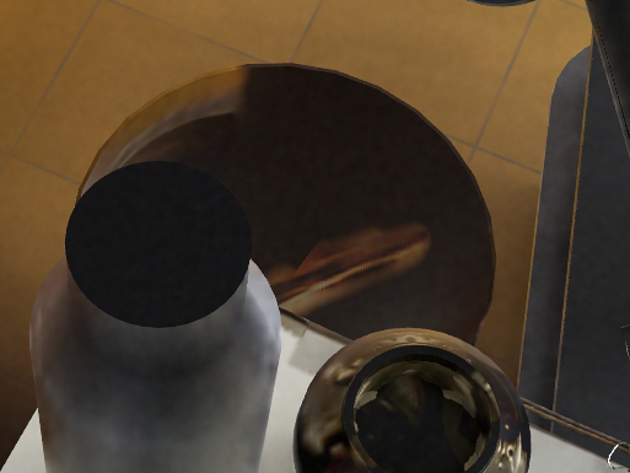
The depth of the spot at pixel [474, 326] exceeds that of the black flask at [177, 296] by seventy-one centimetres.
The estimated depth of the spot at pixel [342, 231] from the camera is one hundred forty-seven centimetres.
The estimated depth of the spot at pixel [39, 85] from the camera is one hundred seventy-two centimetres.
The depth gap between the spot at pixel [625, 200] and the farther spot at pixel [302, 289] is thirty-one centimetres.
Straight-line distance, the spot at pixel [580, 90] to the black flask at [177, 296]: ninety-eight centimetres.
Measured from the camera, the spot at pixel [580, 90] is one hundred forty-nine centimetres away.
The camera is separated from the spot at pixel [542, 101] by one hundred seventy-six centimetres.
